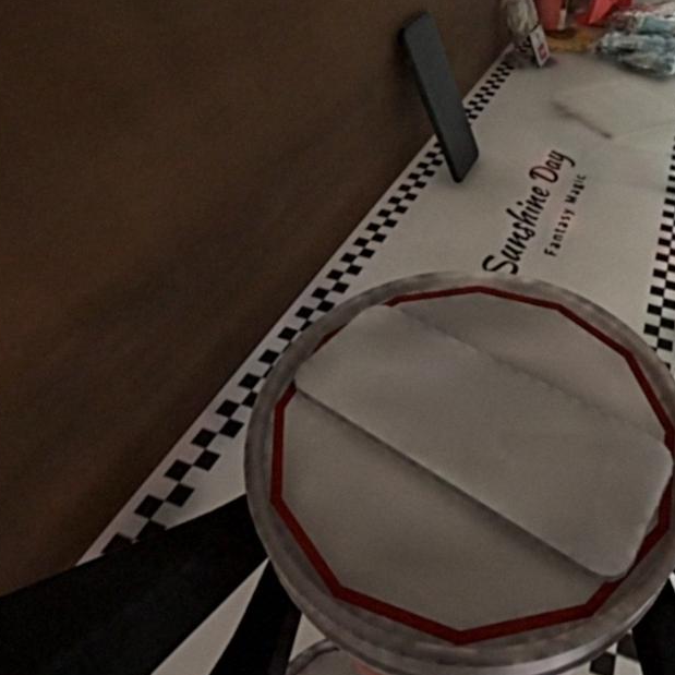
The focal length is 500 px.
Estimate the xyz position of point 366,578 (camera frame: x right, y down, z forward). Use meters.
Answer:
(0.005, 0.029, 0.059)

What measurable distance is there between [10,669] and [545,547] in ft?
0.170

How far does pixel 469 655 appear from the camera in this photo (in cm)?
4.8

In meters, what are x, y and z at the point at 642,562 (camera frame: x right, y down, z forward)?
(0.038, 0.028, 0.051)

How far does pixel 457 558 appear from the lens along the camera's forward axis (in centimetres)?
5.7

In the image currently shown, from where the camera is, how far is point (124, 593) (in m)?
0.058

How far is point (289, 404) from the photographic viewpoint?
0.079 metres

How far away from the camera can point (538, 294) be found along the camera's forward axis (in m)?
0.085

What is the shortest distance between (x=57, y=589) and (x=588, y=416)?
0.067m

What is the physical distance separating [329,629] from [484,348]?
0.046 m

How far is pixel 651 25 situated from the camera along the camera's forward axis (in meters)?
0.730

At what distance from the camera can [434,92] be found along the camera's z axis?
1.731ft

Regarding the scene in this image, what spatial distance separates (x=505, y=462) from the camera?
62 millimetres
